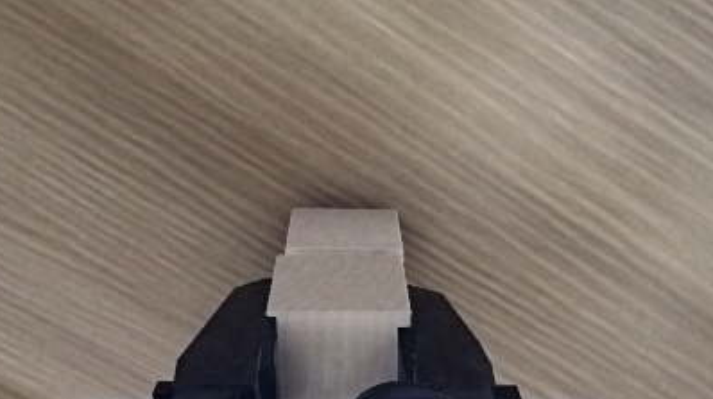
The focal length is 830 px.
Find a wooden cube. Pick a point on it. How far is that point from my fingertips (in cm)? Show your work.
Where the fingertips would meet: at (339, 330), depth ≈ 19.5 cm
Wooden cube: at (326, 222), depth ≈ 21.3 cm
Forward = object depth − fingertip depth = 21.3 − 19.5 = 1.8 cm
Right of the fingertips ≈ -0.3 cm
Down from the fingertips ≈ -2.5 cm
Distance = √(forward² + right² + down²) = √(1.8² + (-0.3)² + (-2.5)²) = 3.1 cm
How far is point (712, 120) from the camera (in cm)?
21.6
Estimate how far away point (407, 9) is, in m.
0.207
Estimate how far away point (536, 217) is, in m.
0.226
